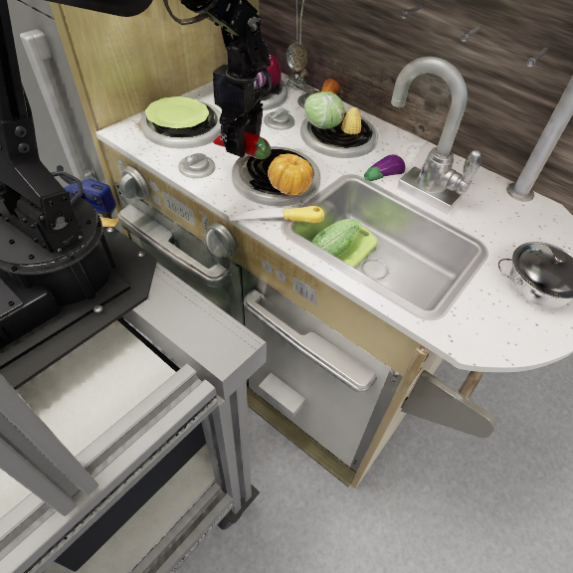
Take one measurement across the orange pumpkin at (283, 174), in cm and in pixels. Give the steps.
True size ≈ 6.1 cm
Endpoints: (267, 171), (310, 181)
Size in the image = √((310 − 267)² + (181 − 171)²) = 44 px
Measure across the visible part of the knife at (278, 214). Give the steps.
True size ≈ 12.6 cm
Endpoints: (233, 214), (324, 214)
Size in the image = 324 − 233 = 91 px
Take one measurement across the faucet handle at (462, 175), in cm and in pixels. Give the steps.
True size ≈ 6.9 cm
Endpoints: (455, 191), (476, 150)
Size in the image = √((476 − 455)² + (191 − 150)²) = 46 px
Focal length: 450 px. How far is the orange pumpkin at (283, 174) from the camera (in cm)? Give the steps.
Depth = focal length × true size ÷ size in the image = 450 × 6.1 ÷ 44 = 62.4 cm
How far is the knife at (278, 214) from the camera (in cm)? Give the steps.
Depth = focal length × true size ÷ size in the image = 450 × 12.6 ÷ 91 = 62.3 cm
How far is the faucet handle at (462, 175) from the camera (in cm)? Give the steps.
Depth = focal length × true size ÷ size in the image = 450 × 6.9 ÷ 46 = 67.5 cm
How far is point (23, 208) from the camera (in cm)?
39.1
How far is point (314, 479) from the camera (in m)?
0.943
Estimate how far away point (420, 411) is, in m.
0.660
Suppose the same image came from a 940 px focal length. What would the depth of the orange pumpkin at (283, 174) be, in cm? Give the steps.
Depth = focal length × true size ÷ size in the image = 940 × 6.1 ÷ 44 = 130.3 cm
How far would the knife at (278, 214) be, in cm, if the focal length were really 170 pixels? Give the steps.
Depth = focal length × true size ÷ size in the image = 170 × 12.6 ÷ 91 = 23.5 cm
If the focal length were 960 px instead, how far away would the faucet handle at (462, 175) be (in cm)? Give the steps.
Depth = focal length × true size ÷ size in the image = 960 × 6.9 ÷ 46 = 144.0 cm
